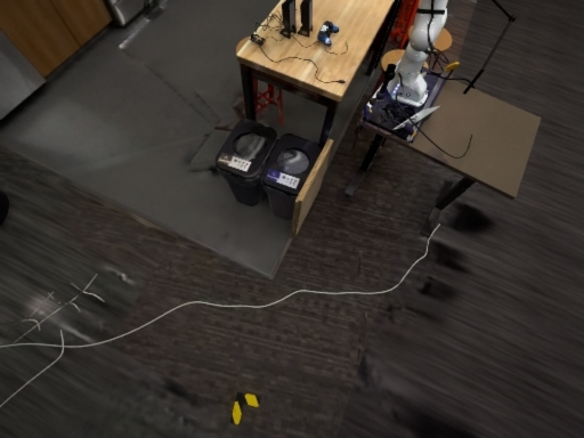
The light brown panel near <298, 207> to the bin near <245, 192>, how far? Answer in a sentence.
I get 49 cm.
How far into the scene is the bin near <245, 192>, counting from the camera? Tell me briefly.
Around 196 cm.
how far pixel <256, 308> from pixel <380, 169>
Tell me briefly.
About 151 cm apart.
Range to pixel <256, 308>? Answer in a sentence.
I'd say 190 cm.
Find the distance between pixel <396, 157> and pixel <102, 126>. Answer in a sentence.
My estimate is 255 cm.
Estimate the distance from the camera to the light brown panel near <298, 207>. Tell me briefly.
Depth: 165 cm.
